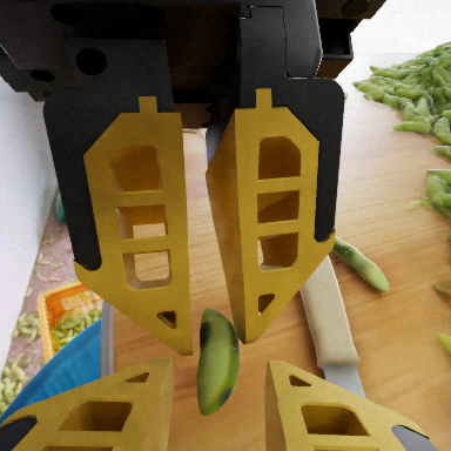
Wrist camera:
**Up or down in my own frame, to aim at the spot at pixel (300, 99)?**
up

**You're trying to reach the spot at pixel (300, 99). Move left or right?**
right

